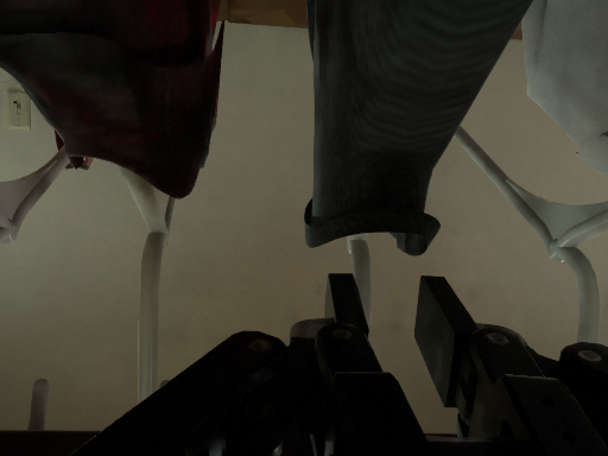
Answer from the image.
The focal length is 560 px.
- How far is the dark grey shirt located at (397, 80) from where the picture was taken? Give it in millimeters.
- 106 mm
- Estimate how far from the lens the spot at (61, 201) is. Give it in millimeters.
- 1878 mm
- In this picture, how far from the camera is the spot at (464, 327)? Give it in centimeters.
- 13.8 cm
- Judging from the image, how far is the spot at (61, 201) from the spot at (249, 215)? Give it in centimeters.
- 63.5 cm
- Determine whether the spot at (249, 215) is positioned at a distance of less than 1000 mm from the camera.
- no
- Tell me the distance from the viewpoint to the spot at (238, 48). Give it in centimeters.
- 187.4 cm
